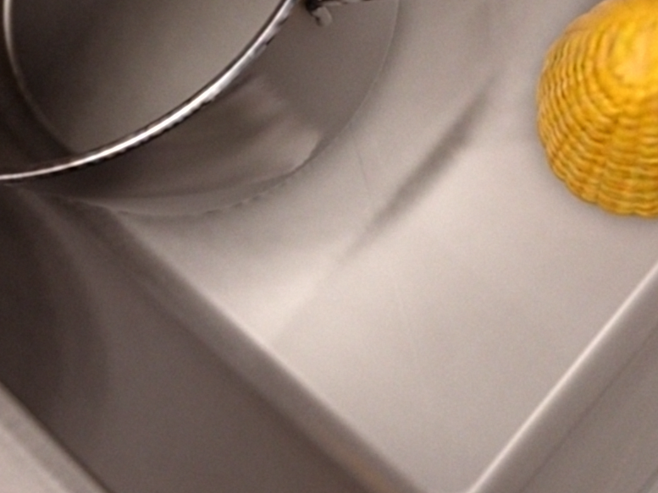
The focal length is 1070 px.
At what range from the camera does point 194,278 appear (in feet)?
0.656

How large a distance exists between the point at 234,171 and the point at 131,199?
17mm

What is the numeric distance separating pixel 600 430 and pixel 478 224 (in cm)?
4.7

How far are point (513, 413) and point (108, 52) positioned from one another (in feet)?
0.336

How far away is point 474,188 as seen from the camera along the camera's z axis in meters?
0.189

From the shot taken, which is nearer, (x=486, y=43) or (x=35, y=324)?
(x=35, y=324)

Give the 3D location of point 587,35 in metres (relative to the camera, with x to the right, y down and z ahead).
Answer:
(0.039, -0.032, 0.159)

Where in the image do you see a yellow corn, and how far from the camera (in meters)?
(633, 75), 0.152 meters

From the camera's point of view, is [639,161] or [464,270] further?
[464,270]

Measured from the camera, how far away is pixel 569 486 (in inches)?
5.84

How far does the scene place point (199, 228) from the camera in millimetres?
201

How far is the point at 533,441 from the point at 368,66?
7.0 cm

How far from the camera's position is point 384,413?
0.621ft

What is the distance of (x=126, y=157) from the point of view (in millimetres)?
142

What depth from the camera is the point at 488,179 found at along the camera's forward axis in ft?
0.619

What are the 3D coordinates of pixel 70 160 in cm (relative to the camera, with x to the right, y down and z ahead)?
(-3.2, -1.1, 13.5)

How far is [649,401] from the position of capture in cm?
14.2

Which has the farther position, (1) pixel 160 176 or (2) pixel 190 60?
(2) pixel 190 60
